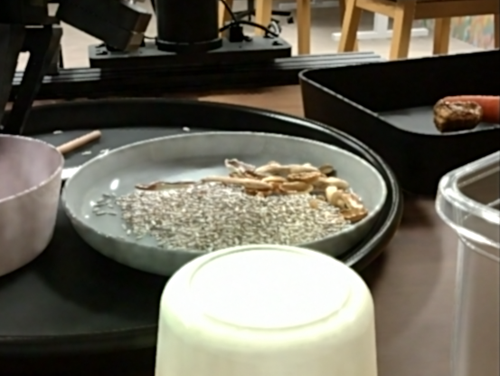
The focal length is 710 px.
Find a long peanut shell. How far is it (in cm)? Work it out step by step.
Location: (250, 184)
Endpoints: (203, 178), (271, 185)
Size in the image = √((271 - 203)² + (185 - 178)²) = 68 px
Actual size ≈ 4.4 cm
Distance = focal length × actual size / size in the image = 710 × 4.4 / 68 = 45.9 cm
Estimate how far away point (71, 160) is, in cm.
52.0
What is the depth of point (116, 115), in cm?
59.0
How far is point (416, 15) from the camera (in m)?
1.662
